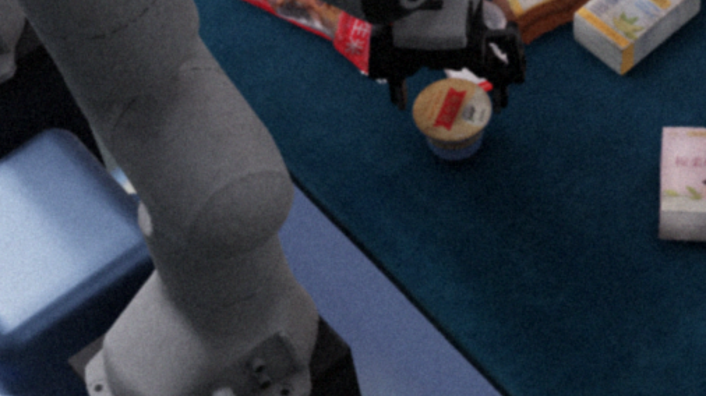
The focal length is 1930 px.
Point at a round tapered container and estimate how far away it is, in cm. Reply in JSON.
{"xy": [461, 126], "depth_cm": 185.6}
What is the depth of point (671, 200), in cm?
179.3
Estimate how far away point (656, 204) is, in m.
1.852
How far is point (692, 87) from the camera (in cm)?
191.7
